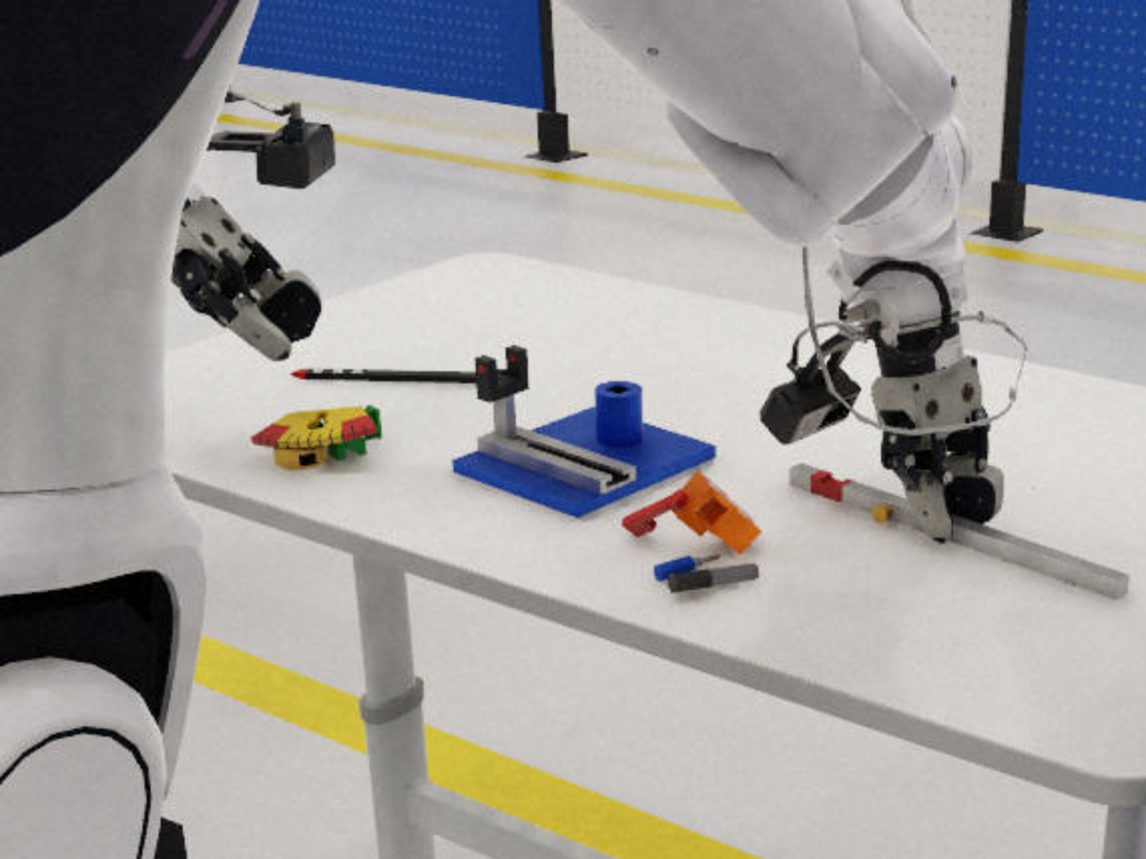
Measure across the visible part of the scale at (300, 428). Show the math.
Physical size: about 9.1 cm
Edges: (255, 434), (373, 422)
Size in the image = sqrt((373 - 255)^2 + (434 - 422)^2) = 119 px
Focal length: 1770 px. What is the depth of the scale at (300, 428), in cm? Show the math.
Depth = focal length * physical size / size in the image = 1770 * 9.1 / 119 = 135.4 cm
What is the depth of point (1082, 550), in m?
1.209
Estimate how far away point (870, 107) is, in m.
0.788
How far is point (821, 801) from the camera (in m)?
2.208
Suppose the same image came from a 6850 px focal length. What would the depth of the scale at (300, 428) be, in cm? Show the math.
Depth = focal length * physical size / size in the image = 6850 * 9.1 / 119 = 523.8 cm
